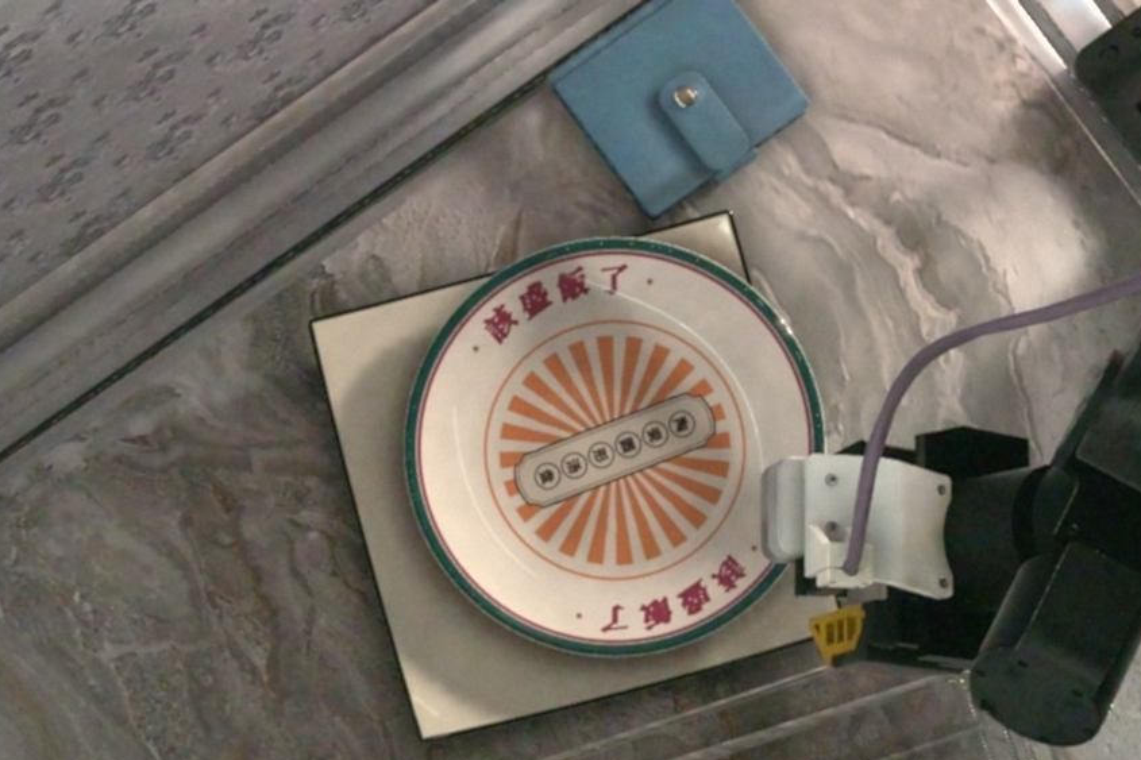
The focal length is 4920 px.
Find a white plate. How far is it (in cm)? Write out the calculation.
Location: (627, 474)
Endpoints: (545, 645), (676, 247)
Span in the image = √((676 - 545)² + (645 - 247)²) = 419 px
True span ≈ 20.1 cm
Distance = focal length × true span / span in the image = 4920 × 20.1 / 419 = 236.0 cm
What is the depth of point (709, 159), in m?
2.382
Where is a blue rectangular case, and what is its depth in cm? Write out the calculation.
Location: (689, 119)
Endpoints: (599, 156), (761, 36)
Span in the image = √((761 - 599)² + (156 - 36)²) = 202 px
True span ≈ 9.8 cm
Distance = focal length × true span / span in the image = 4920 × 9.8 / 202 = 238.7 cm
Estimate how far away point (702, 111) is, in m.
2.385
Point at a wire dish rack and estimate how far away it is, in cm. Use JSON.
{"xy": [791, 729], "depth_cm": 233.8}
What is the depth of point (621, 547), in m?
2.362
